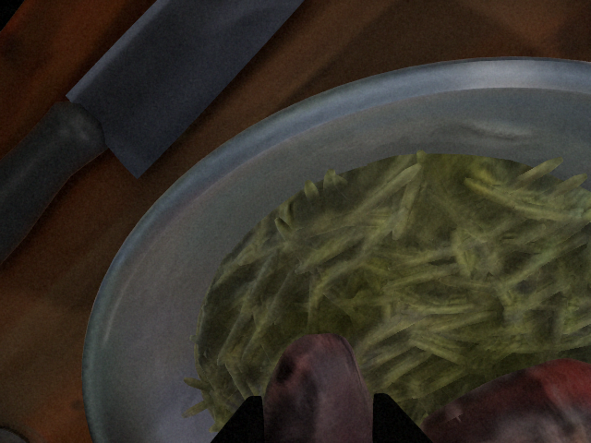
The distance from the camera to the kitchen knife seen at [199, 45] is 118 mm.
The camera sees the surface at [268, 217] at a depth of 110 mm.
The real-world distance between the kitchen knife seen at [199, 45] and the surface at [236, 190] is approximately 43 mm.
Between the surface at [264, 15] and the surface at [253, 170], the distance is 45 mm.
In camera coordinates, the surface at [342, 287] has a depth of 114 mm.
